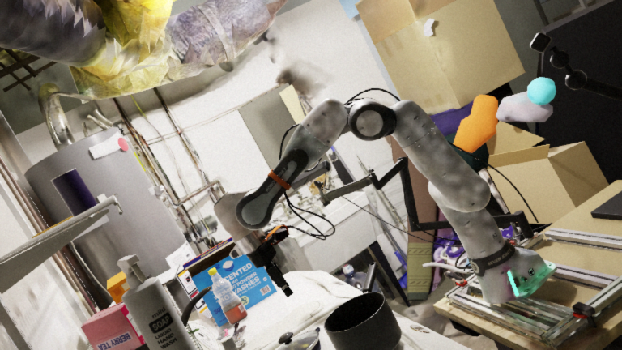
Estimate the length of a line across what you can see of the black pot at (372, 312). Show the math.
True span ≈ 19.4 cm
Edges: (324, 327), (388, 304)
Span in the image = √((388 - 324)² + (327 - 304)²) = 68 px
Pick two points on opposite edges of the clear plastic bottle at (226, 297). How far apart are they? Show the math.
True span ≈ 24.4 cm
Edges: (210, 269), (240, 320)
Span in the image = √((240 - 210)² + (320 - 269)²) = 59 px
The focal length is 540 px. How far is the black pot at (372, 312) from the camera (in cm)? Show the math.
Distance from the camera = focal length × true span / span in the image = 540 × 19.4 / 68 = 154.1 cm
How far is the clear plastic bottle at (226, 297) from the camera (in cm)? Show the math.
Distance from the camera = focal length × true span / span in the image = 540 × 24.4 / 59 = 223.3 cm
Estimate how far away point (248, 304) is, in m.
2.292
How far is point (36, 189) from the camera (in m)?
2.418
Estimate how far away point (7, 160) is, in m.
2.504
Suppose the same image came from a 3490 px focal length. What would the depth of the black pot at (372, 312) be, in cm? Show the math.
Distance from the camera = focal length × true span / span in the image = 3490 × 19.4 / 68 = 995.7 cm
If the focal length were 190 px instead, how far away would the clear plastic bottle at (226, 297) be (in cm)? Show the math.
Distance from the camera = focal length × true span / span in the image = 190 × 24.4 / 59 = 78.6 cm
